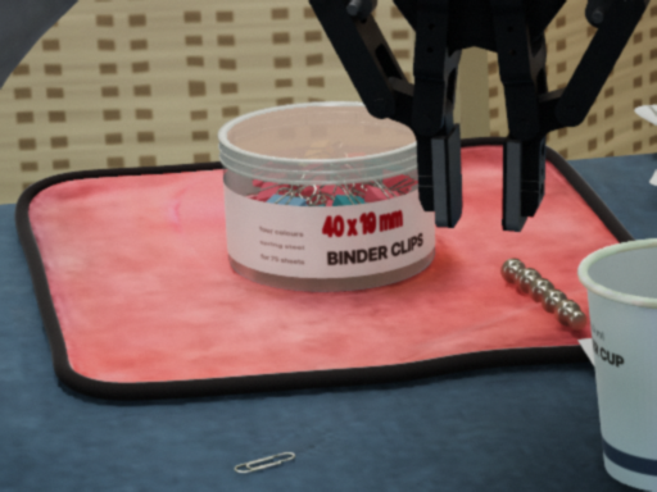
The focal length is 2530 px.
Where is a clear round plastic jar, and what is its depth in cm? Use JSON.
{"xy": [315, 227], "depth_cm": 119.8}
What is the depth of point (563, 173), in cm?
138.0
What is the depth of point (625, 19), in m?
0.938
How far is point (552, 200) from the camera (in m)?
1.338
